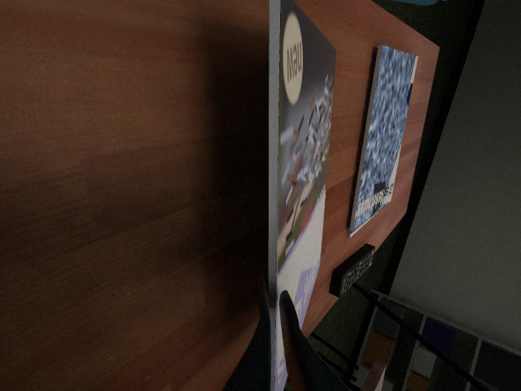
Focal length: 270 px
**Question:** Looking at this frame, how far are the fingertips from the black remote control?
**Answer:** 12.9 inches

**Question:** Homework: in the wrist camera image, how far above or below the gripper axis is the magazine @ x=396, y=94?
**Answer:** Up 4.7 inches

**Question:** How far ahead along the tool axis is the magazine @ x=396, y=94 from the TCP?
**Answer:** 13.1 inches

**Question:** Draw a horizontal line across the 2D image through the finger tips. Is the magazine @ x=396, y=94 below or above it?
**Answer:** Above

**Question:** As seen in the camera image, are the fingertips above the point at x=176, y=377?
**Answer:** Yes

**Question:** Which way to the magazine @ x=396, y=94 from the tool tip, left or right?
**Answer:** Right

